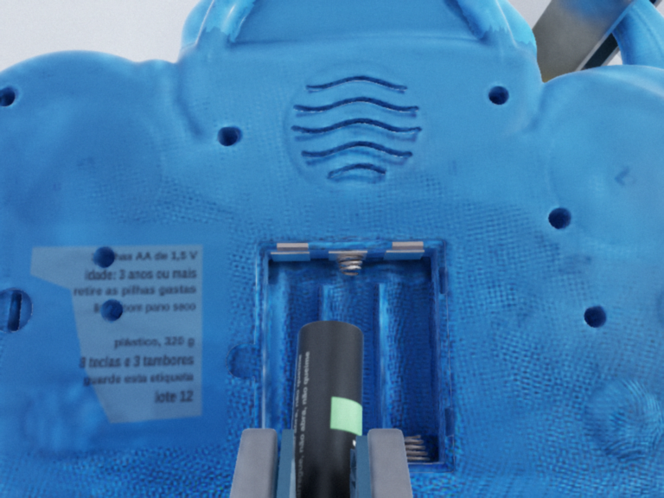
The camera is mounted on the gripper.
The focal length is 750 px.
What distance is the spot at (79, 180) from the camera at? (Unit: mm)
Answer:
194mm.
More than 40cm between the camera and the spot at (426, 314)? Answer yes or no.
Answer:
No.
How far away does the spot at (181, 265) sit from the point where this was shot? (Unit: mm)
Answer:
192mm.
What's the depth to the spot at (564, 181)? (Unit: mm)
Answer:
197mm.
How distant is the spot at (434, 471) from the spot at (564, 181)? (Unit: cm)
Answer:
8.2cm.
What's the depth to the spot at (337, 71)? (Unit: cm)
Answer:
20.4cm.
